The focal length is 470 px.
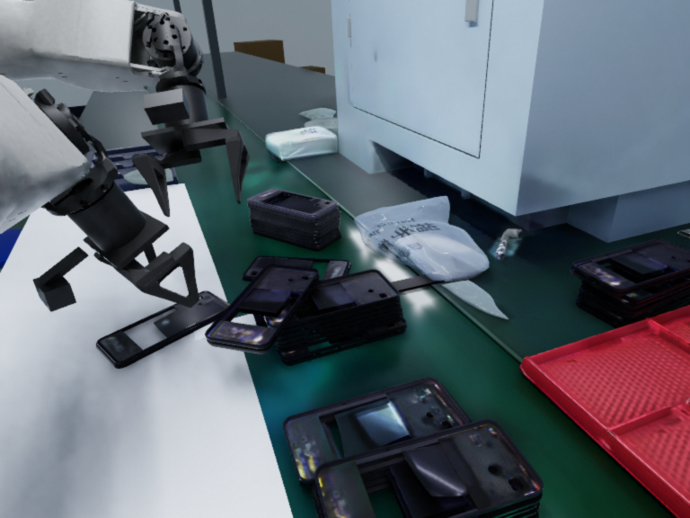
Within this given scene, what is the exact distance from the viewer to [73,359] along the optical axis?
554 millimetres

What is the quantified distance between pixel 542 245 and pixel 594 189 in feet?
0.391

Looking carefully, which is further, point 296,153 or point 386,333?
point 296,153

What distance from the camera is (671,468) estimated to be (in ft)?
1.251

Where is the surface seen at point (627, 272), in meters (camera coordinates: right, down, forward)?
(0.372, 0.018, 0.614)

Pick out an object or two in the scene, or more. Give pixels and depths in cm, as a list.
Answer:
- translucent plastic bag [404,242]: 69.3 cm
- black housing [191,317]: 60.7 cm
- translucent plastic packaging [459,288]: 63.6 cm

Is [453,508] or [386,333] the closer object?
[453,508]

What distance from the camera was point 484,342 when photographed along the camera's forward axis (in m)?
0.555

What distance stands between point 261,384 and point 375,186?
0.638 metres

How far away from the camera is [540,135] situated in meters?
0.606

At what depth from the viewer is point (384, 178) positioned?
1096mm

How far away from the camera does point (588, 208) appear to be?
2.556ft

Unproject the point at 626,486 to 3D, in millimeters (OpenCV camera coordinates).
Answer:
(231, 187, 382)

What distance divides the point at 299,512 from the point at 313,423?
0.078m

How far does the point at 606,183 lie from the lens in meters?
0.685

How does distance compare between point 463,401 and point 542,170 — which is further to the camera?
point 542,170

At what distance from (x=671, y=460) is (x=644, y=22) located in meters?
0.518

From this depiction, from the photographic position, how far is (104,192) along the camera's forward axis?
18.10 inches
